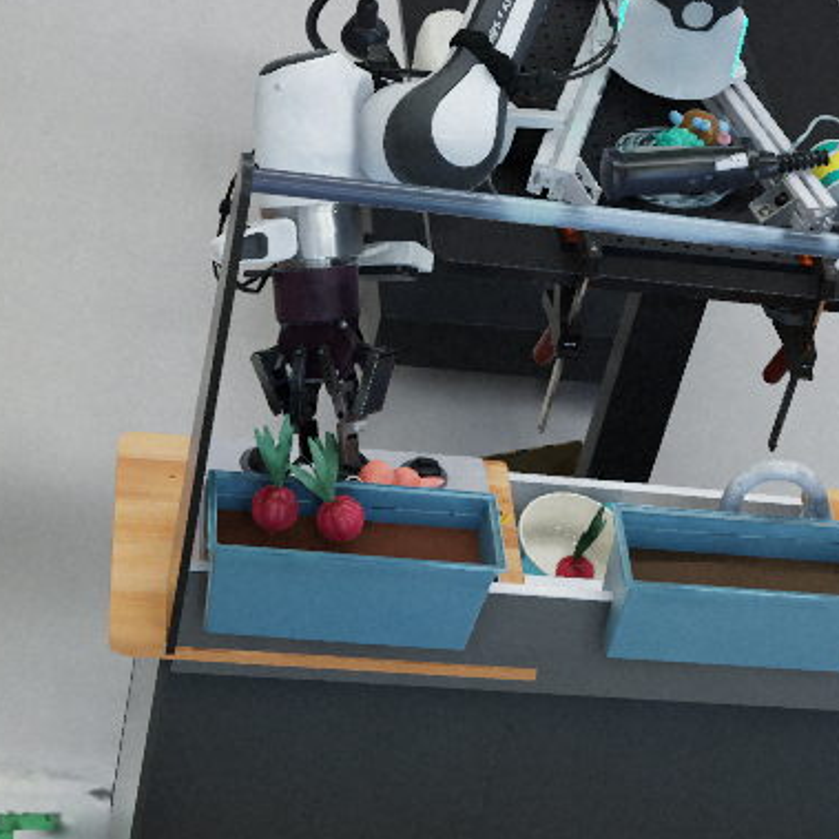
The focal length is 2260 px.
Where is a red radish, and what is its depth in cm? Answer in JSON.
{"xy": [330, 516], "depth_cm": 199.0}
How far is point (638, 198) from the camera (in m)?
2.510
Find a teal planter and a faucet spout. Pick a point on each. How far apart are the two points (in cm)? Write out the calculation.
Teal planter: at (809, 594), depth ≈ 204.9 cm
Faucet spout: at (784, 470), depth ≈ 210.1 cm
Offset in the image plane ≈ 10.9 cm
Depth offset = 210.1 - 204.9 = 5.2 cm
Total distance = √(offset in the image plane² + depth offset²) = √(10.9² + 5.2²) = 12.1 cm
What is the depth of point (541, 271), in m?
2.386
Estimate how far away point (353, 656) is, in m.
2.089
